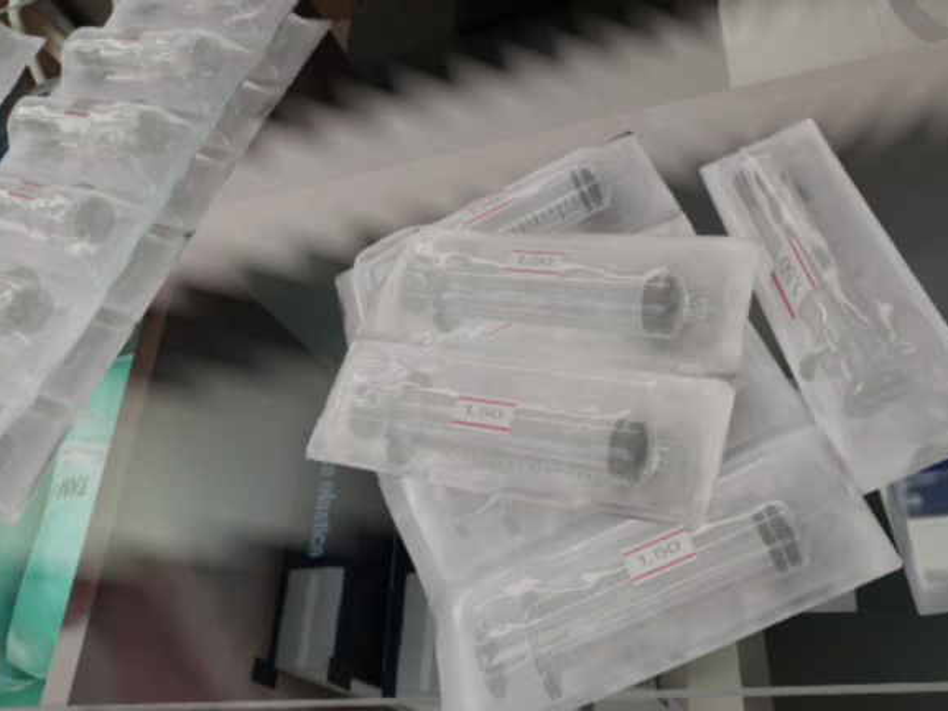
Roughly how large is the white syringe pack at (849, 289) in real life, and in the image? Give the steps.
Actual size ≈ 12.8 cm
Opposite edges: (774, 133), (934, 463)
Apparent size = √((934 - 774)² + (463 - 133)²) = 367 px
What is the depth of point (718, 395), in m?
0.284
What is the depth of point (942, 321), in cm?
29.0
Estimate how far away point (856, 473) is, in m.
0.275
